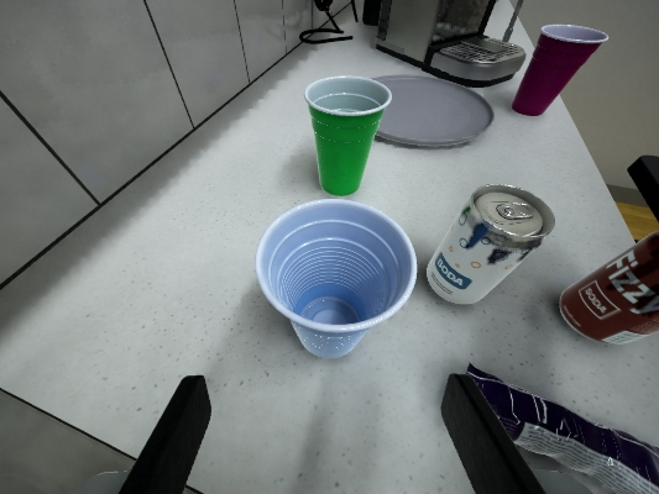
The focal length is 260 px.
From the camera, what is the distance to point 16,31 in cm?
21.9

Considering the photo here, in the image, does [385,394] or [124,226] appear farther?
[124,226]

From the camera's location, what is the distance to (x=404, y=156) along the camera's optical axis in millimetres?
413

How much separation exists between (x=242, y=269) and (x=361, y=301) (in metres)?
0.131

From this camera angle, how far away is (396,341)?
235 millimetres

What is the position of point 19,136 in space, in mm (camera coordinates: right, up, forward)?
(-297, 105, 236)

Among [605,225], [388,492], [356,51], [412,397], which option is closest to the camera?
[388,492]

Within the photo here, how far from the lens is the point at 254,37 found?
538 mm

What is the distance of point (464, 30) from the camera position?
626 millimetres

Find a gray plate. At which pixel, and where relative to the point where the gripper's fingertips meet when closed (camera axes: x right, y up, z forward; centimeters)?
(435,103), offset (20.6, 32.5, 41.2)

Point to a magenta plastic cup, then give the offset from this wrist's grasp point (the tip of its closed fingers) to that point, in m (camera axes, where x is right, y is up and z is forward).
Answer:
[550,58], offset (0.351, 0.345, 0.327)

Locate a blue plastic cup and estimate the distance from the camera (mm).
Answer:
[364, 272], 208 mm

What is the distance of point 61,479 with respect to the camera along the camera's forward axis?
16.5 cm

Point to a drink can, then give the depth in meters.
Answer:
[632,304], 0.200 meters

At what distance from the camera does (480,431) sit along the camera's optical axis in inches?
2.97

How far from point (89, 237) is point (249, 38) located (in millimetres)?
485

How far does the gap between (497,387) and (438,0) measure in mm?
700

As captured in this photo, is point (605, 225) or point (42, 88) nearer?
point (42, 88)

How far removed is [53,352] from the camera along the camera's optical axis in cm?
21.5

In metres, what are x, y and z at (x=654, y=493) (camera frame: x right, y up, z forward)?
(0.194, -0.148, 0.166)

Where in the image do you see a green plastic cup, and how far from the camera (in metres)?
[336, 131], 0.268 metres

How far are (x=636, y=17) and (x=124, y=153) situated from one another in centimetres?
189.7

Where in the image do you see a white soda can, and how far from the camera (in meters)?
(455, 271), 0.224 meters
